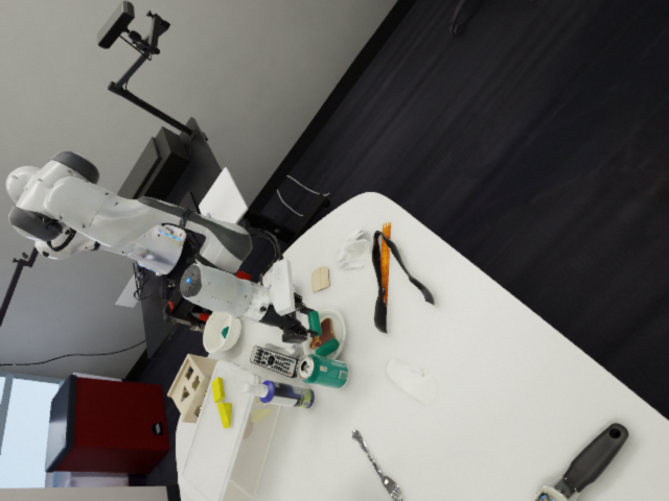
the plastic bin near [255, 428] camera depth	105.8 cm.
range to the tan bread slice toy near [322, 280]	118.1 cm.
camera range to the blue bottle near [283, 395]	98.7 cm.
viewer distance to the surface at [646, 199]	138.5 cm.
the white napkin near [349, 253] z distance from camera	113.3 cm.
sensor-to-black handled utensil near [583, 462] distance	62.0 cm.
lens-to-surface at [123, 207] distance	88.8 cm.
which farther the surface at [457, 455] vs the surface at [642, 280]	The surface at [642, 280].
